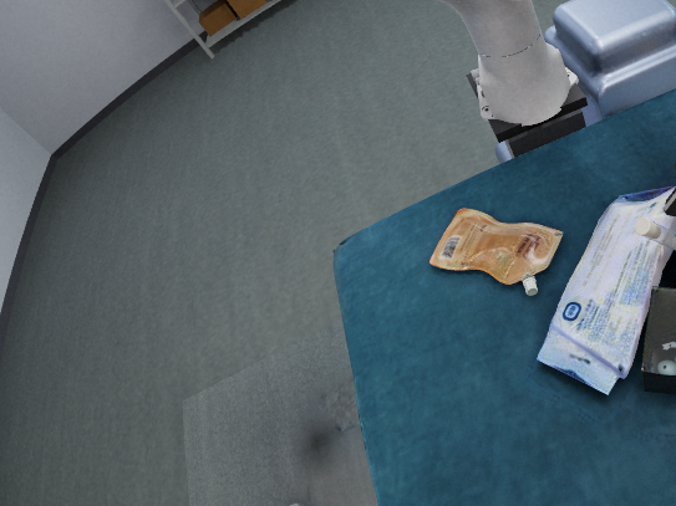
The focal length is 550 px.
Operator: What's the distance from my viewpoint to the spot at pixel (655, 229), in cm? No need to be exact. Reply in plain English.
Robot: That's 49 cm.
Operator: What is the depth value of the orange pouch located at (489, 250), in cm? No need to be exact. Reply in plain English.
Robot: About 76 cm from the camera.
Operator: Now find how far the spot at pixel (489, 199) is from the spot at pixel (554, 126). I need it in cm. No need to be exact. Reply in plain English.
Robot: It's about 19 cm.
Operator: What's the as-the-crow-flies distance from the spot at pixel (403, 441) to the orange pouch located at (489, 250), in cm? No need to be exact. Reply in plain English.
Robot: Straight line: 29 cm.
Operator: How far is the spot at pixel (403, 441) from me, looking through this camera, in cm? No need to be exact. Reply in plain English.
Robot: 69 cm from the camera.
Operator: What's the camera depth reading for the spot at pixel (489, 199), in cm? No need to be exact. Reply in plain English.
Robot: Its depth is about 84 cm.
